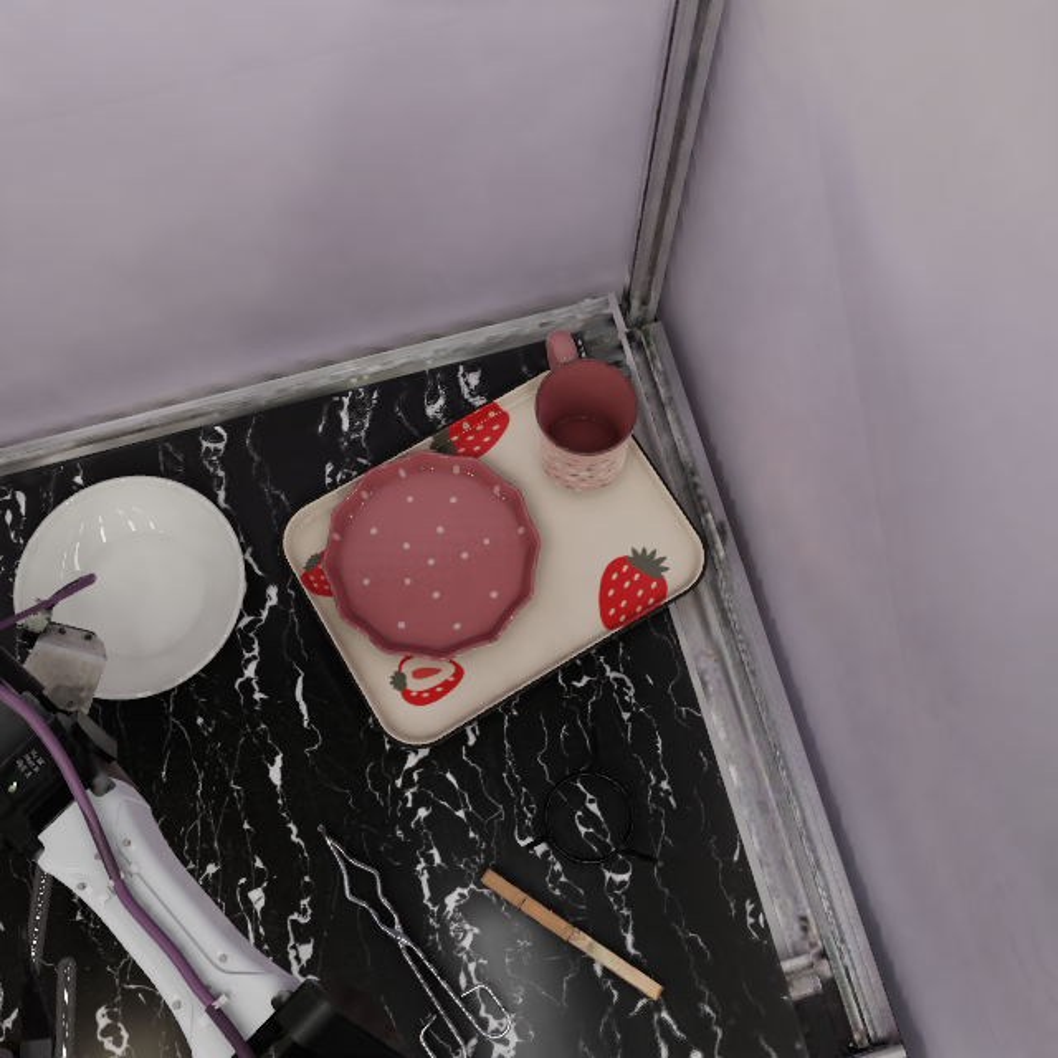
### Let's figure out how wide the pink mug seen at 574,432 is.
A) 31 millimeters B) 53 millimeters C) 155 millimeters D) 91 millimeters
D

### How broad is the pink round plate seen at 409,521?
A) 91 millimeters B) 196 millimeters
B

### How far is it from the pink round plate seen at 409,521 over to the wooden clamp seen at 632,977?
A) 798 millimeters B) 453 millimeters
B

